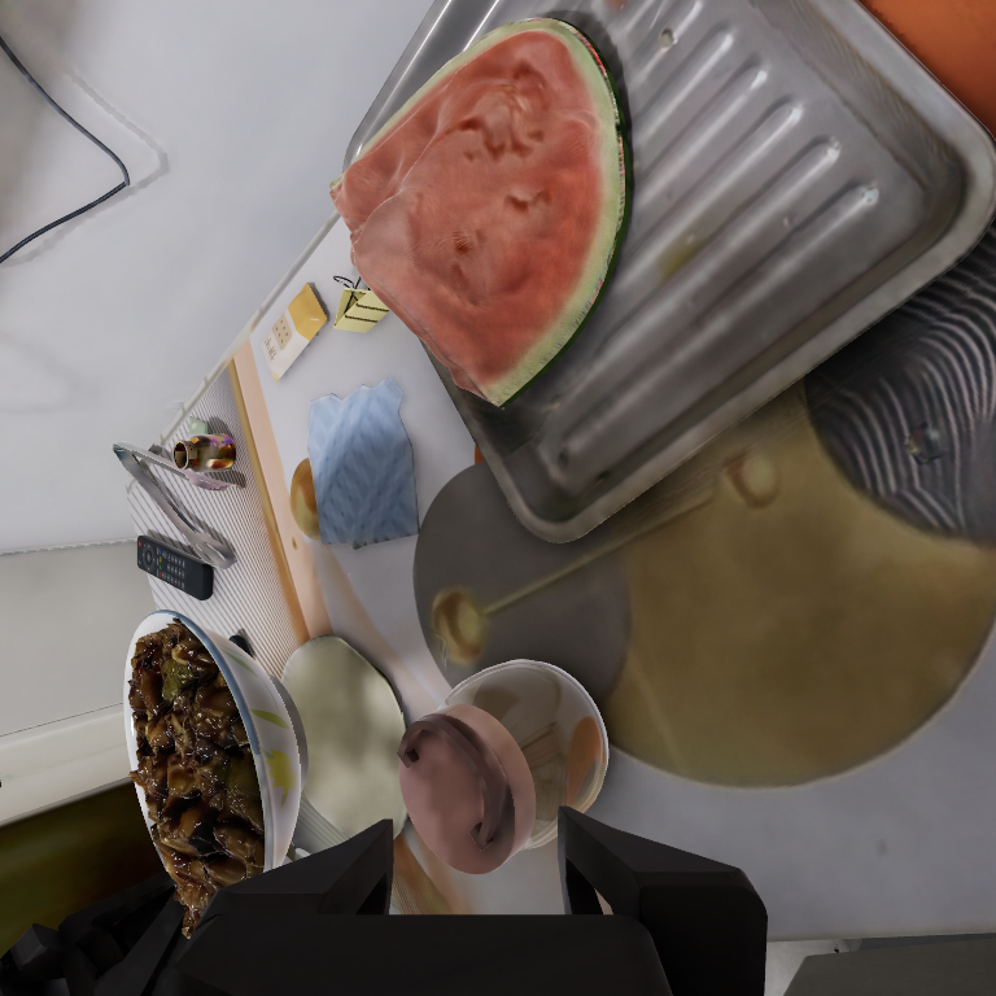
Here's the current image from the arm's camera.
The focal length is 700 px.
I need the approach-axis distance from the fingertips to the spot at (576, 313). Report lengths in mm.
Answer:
248 mm
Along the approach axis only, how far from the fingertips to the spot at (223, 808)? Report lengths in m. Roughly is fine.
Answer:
0.17 m
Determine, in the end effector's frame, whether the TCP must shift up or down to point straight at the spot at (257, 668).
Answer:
down
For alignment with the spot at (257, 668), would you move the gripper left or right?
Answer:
left
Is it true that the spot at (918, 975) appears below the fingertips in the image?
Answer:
yes
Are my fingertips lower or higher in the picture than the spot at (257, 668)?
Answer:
lower
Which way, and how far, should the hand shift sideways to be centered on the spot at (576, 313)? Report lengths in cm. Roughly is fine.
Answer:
right: 6 cm
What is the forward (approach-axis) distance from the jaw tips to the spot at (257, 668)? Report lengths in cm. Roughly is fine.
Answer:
20 cm
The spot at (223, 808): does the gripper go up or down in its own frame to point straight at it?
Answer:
down
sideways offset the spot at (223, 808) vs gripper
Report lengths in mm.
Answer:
left: 127 mm
